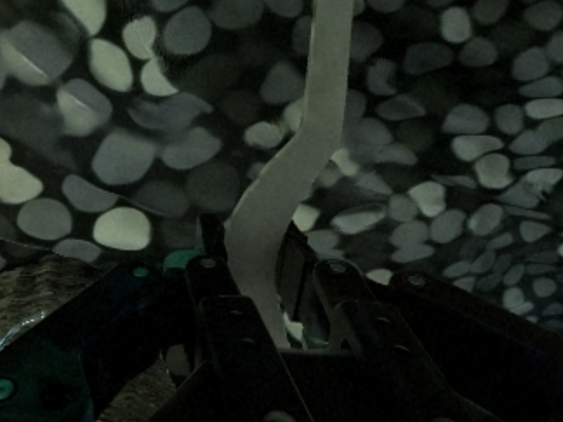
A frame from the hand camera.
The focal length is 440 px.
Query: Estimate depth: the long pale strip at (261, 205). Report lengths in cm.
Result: The long pale strip at (261, 205) appears at a camera distance of 15 cm.
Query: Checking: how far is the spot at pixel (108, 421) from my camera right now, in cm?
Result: Measured from the camera, the spot at pixel (108, 421) is 25 cm away.
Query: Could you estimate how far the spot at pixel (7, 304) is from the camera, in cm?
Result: Looking through the camera, the spot at pixel (7, 304) is about 30 cm away.
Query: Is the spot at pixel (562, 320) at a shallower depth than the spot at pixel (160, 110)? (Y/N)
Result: N
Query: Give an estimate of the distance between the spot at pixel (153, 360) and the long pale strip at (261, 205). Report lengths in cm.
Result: In the real scene, the spot at pixel (153, 360) and the long pale strip at (261, 205) are separated by 6 cm, point to point.
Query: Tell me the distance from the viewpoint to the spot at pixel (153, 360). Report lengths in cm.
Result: Measured from the camera, the spot at pixel (153, 360) is 12 cm away.
